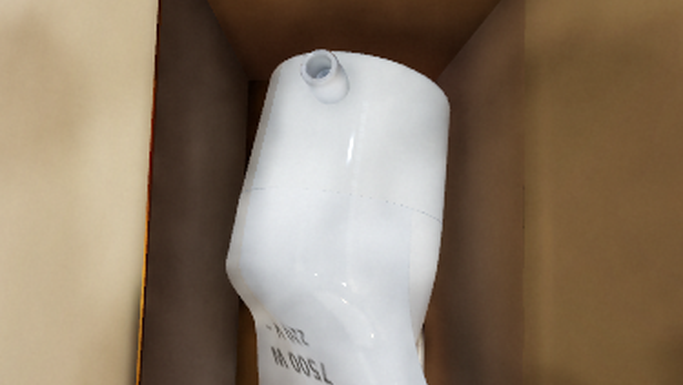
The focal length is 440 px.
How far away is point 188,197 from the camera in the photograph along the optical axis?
6.93 inches

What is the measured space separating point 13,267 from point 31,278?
0.013 metres

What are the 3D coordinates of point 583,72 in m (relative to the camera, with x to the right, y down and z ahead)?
(0.073, -0.036, 0.121)

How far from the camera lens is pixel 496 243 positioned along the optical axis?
165 mm

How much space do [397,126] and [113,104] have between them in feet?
0.330

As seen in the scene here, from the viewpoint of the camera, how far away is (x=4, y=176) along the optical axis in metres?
0.185

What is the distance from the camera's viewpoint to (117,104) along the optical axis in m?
0.150

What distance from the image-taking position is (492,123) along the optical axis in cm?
17.3

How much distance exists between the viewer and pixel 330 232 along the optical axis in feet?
0.563

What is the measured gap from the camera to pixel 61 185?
0.163m

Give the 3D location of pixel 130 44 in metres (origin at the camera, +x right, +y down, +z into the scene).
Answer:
(-0.061, -0.045, 0.148)

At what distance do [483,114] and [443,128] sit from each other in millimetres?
26

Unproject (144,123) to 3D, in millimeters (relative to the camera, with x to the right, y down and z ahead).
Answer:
(-55, -21, 142)

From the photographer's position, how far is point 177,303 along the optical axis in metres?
0.167

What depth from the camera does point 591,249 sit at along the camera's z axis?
0.115 metres
